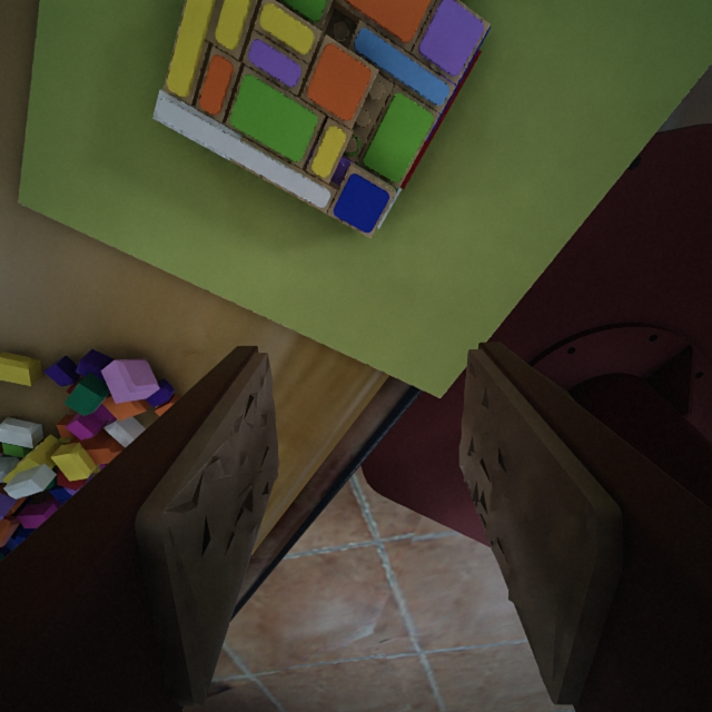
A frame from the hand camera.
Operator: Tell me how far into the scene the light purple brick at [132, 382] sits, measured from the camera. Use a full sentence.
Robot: The camera sees the light purple brick at [132, 382] at a depth of 17.5 cm.
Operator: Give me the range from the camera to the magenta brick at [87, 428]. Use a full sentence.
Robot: The depth of the magenta brick at [87, 428] is 19.2 cm.
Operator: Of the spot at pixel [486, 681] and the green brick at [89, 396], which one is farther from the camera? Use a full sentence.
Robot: Given the green brick at [89, 396] and the spot at pixel [486, 681], the farther one from the lens is the spot at pixel [486, 681].
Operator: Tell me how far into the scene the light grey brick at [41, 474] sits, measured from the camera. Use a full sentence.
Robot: The light grey brick at [41, 474] appears at a camera distance of 19.0 cm.
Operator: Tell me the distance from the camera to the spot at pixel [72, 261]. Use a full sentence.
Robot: The spot at pixel [72, 261] is at a depth of 16.7 cm.
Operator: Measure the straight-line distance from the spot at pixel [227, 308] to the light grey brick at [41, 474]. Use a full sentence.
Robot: The distance separating the spot at pixel [227, 308] and the light grey brick at [41, 474] is roughly 11.8 cm.
